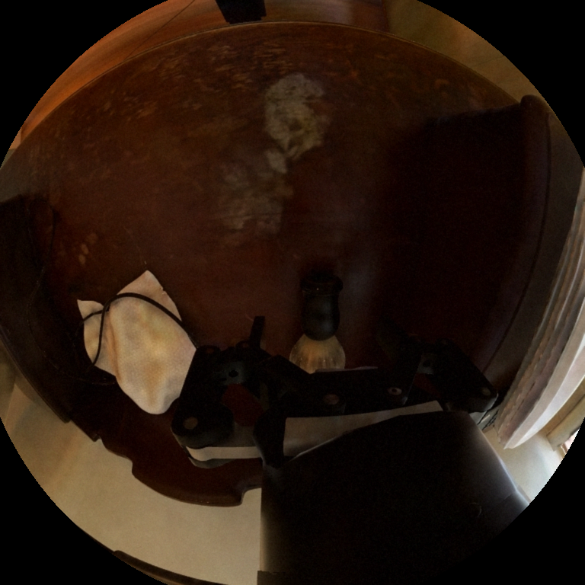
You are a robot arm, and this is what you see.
Find the depth of the spot at (x=480, y=337). In centimetres, please.
Answer: 10.2
If I'm looking through this camera, how far away is the spot at (x=256, y=218) in centimetres?
Answer: 17.3
which one closer to camera, the spot at (x=462, y=185) or the black cord at (x=185, y=328)?
Answer: spot at (x=462, y=185)
